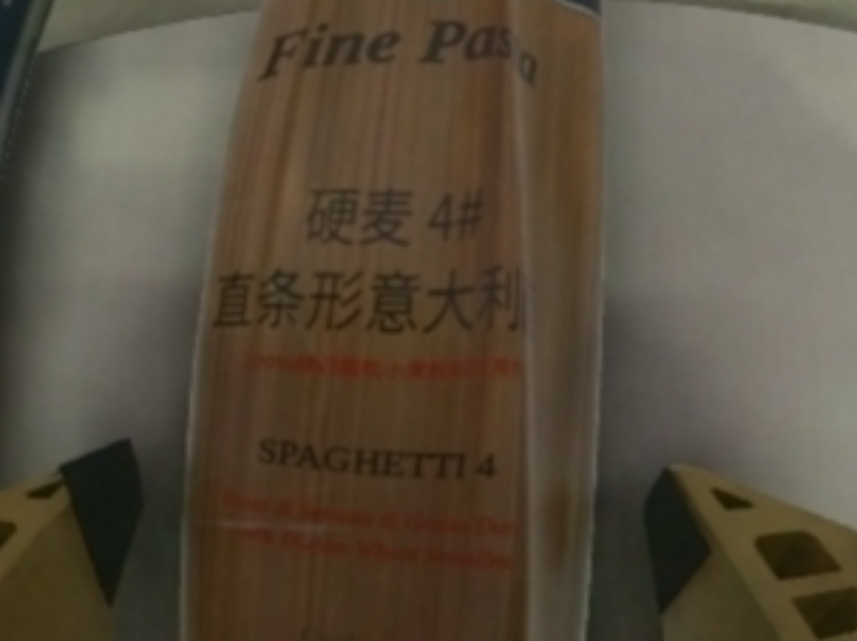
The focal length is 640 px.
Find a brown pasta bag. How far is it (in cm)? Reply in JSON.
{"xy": [376, 398], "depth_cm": 9.0}
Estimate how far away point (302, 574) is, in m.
0.087
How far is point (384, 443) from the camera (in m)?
0.089
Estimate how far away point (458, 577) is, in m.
0.083
